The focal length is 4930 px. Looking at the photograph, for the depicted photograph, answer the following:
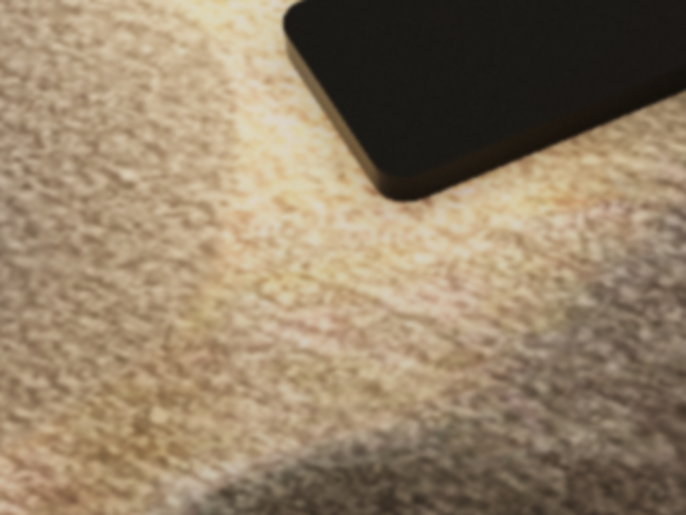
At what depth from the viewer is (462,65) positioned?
4.275 feet

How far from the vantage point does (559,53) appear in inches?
51.32

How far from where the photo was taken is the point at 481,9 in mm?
1316

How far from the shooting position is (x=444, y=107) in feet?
4.245

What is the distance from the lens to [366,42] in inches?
51.63

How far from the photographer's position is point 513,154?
129.1 centimetres

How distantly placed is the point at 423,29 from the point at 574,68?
0.142ft

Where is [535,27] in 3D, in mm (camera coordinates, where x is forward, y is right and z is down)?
(1310, 51, -61)

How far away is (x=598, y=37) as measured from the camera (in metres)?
1.306

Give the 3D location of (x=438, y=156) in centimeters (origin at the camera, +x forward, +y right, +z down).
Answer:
(128.3, 2.5, -2.6)

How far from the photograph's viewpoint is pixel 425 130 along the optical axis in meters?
1.289

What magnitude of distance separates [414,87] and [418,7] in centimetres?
2.9

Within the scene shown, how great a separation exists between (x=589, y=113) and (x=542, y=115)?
1.3 centimetres

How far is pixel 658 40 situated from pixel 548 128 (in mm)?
41

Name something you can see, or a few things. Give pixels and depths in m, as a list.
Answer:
- black phone (533, 3): 1.316 m
